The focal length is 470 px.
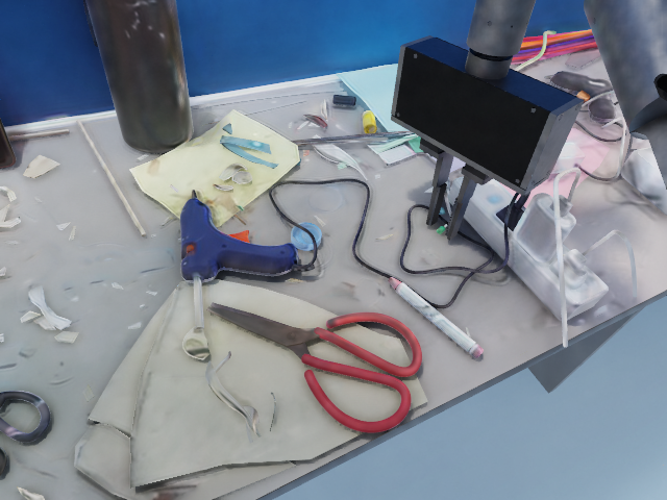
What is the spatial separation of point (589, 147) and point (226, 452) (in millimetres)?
641

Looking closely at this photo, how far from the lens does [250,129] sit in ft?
2.013

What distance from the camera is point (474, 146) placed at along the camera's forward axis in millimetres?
425

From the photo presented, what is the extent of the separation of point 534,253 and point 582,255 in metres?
0.043

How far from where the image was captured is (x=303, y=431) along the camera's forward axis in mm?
372

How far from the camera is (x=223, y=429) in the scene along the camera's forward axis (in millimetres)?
363

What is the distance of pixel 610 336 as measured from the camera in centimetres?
102.6

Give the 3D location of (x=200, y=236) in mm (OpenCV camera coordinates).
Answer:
(-130, -13, 463)

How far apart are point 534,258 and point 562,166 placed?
21.1cm

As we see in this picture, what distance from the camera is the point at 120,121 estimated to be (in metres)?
0.552

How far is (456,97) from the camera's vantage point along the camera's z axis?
0.416 m

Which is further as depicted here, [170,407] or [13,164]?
[13,164]

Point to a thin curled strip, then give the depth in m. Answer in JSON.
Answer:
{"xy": [212, 373], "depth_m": 0.390}

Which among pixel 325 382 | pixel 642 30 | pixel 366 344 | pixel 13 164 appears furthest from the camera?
pixel 13 164

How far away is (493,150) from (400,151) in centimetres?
22.7

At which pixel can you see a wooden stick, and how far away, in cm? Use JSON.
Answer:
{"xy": [125, 203], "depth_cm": 50.8}

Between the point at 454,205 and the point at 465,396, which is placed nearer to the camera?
the point at 465,396

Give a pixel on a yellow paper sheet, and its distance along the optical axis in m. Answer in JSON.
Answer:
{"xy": [206, 160], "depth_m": 0.567}

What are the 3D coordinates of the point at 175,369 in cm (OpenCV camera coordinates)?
(-12.9, 9.8, 38.8)

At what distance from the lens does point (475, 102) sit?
0.404 m

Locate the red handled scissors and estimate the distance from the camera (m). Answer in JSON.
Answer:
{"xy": [246, 321], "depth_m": 0.423}

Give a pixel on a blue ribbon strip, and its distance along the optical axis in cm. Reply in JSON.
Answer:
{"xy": [254, 159], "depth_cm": 57.6}

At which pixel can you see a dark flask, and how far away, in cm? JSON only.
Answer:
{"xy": [127, 48], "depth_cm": 47.3}
